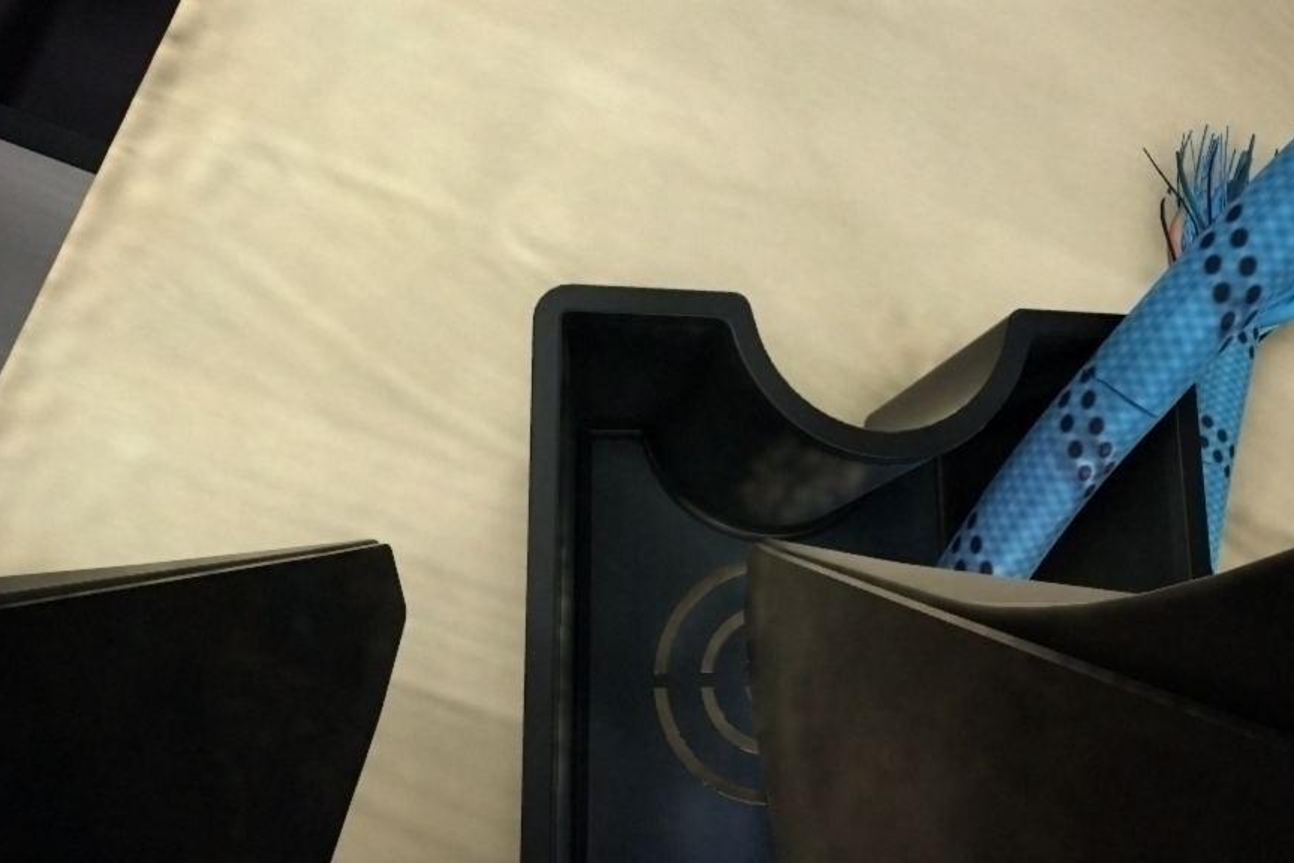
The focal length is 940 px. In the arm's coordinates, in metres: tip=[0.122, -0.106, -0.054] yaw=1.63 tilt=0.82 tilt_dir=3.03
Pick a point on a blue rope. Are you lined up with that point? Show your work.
Blue rope: pixel (1260, 256)
Spot straight below the gripper: (561, 571)
Error right in the image ≈ 0.085 m
Error up in the image ≈ 0.039 m
Image right, in the arm's axes = (cos(yaw), sin(yaw)) = (cos(1.63), sin(1.63)) = (-0.059, 0.998)
Image up, in the arm's axes = (-sin(yaw), cos(yaw)) = (-0.998, -0.059)
Move = error right * image right + error up * image up = 0.085 * (-0.059, 0.998) + 0.039 * (-0.998, -0.059) = (-0.044, 0.083) m
Goal = tip + move = (0.122, -0.106) + (-0.044, 0.083) = (0.078, -0.023) m
Distance to move = sqrt((-0.044)^2 + 0.083^2) = 0.094 m
Lined up (within 0.02 m)? 0.094 >= 0.02, so no
